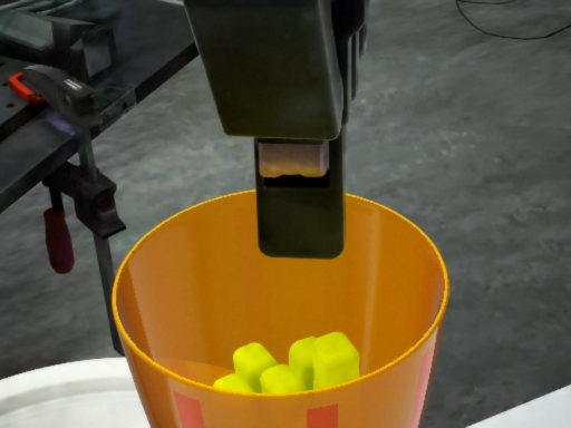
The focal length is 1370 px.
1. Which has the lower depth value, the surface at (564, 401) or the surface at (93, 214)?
the surface at (564, 401)
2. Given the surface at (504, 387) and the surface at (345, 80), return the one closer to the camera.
the surface at (345, 80)
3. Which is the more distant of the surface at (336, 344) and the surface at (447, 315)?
the surface at (447, 315)
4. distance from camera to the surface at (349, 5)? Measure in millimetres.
roughly 313 millimeters
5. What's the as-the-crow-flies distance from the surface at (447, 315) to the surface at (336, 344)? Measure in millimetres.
roughly 1688 millimeters
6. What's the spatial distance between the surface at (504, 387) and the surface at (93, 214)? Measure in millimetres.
roughly 958 millimeters
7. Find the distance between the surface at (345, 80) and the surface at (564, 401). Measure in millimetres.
roughly 301 millimeters
